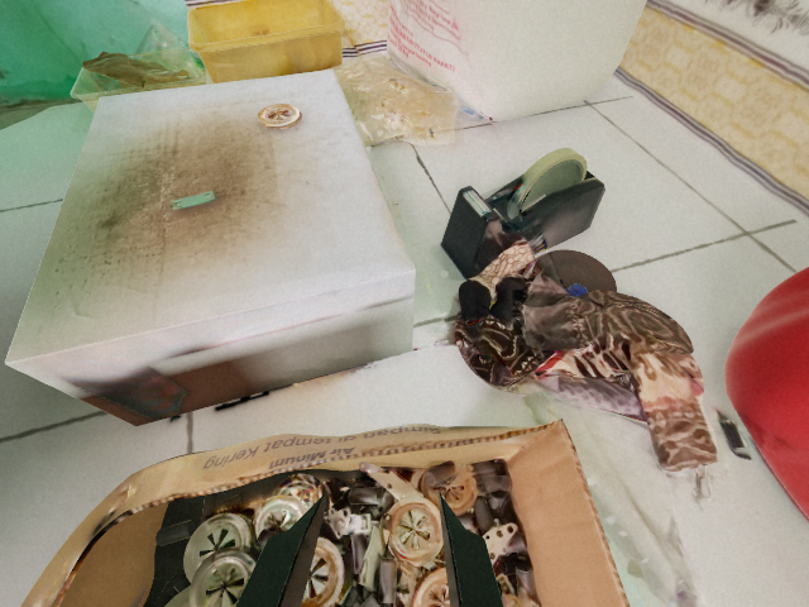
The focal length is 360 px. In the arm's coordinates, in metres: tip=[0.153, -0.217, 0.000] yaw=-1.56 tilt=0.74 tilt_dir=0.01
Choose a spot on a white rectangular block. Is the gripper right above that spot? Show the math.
White rectangular block: at (152, 305)
Spot straight below the gripper: (389, 516)
Offset right in the picture ≈ -0.142 m
Offset up in the picture ≈ 0.105 m
Picture right, in the arm's axes = (cos(yaw), sin(yaw)) = (cos(-1.56), sin(-1.56)) = (0.011, -1.000)
Picture up, in the arm's axes = (-sin(yaw), cos(yaw)) = (1.000, 0.011)
Move = offset right × picture right + offset up × picture up = -0.142 × (0.011, -1.000) + 0.105 × (1.000, 0.011) = (0.103, 0.143) m
Goal = tip + move = (0.153, -0.217) + (0.103, 0.143) = (0.256, -0.074) m
Distance to move = √(0.103² + 0.143²) = 0.176 m
Lined up (within 0.02 m)? 0.176 ≥ 0.02, so no
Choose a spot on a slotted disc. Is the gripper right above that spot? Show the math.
Slotted disc: at (424, 551)
Spot straight below the gripper: (389, 516)
Offset right in the picture ≈ 0.021 m
Offset up in the picture ≈ -0.019 m
Picture right, in the arm's axes = (cos(yaw), sin(yaw)) = (cos(-1.56), sin(-1.56)) = (0.011, -1.000)
Picture up, in the arm's axes = (-sin(yaw), cos(yaw)) = (1.000, 0.011)
Move = offset right × picture right + offset up × picture up = 0.021 × (0.011, -1.000) + (-0.019) × (1.000, 0.011) = (-0.019, -0.021) m
Goal = tip + move = (0.153, -0.217) + (-0.019, -0.021) = (0.134, -0.238) m
Distance to move = √((-0.019)² + (-0.021)²) = 0.028 m
Lined up (within 0.02 m)? 0.028 ≥ 0.02, so no
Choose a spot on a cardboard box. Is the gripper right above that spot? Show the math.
Cardboard box: at (539, 482)
Spot straight below the gripper: (389, 516)
Offset right in the picture ≈ 0.084 m
Offset up in the picture ≈ 0.013 m
Picture right, in the arm's axes = (cos(yaw), sin(yaw)) = (cos(-1.56), sin(-1.56)) = (0.011, -1.000)
Picture up, in the arm's axes = (-sin(yaw), cos(yaw)) = (1.000, 0.011)
Move = offset right × picture right + offset up × picture up = 0.084 × (0.011, -1.000) + 0.013 × (1.000, 0.011) = (0.014, -0.084) m
Goal = tip + move = (0.153, -0.217) + (0.014, -0.084) = (0.167, -0.301) m
Distance to move = √(0.014² + (-0.084)²) = 0.085 m
Lined up (within 0.02 m)? 0.085 ≥ 0.02, so no
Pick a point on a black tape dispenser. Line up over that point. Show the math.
Black tape dispenser: at (482, 239)
Spot straight below the gripper: (389, 516)
Offset right in the picture ≈ 0.081 m
Offset up in the picture ≈ 0.219 m
Picture right, in the arm's axes = (cos(yaw), sin(yaw)) = (cos(-1.56), sin(-1.56)) = (0.011, -1.000)
Picture up, in the arm's axes = (-sin(yaw), cos(yaw)) = (1.000, 0.011)
Move = offset right × picture right + offset up × picture up = 0.081 × (0.011, -1.000) + 0.219 × (1.000, 0.011) = (0.220, -0.079) m
Goal = tip + move = (0.153, -0.217) + (0.220, -0.079) = (0.373, -0.296) m
Distance to move = √(0.220² + (-0.079)²) = 0.234 m
Already lined up (within 0.02 m)? 0.234 ≥ 0.02, so no
